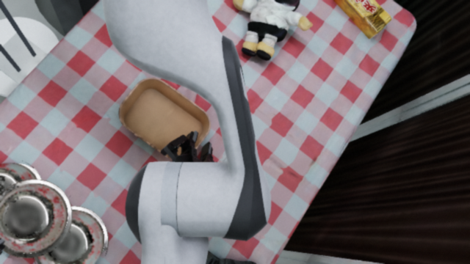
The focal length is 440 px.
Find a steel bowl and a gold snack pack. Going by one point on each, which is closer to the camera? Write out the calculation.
Steel bowl: at (37, 216), depth ≈ 72.2 cm
Gold snack pack: at (366, 18), depth ≈ 97.0 cm
Comparison: 72.2 < 97.0
Closer: steel bowl
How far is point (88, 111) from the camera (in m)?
0.86
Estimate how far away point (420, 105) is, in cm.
114.0
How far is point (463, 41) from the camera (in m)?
1.01
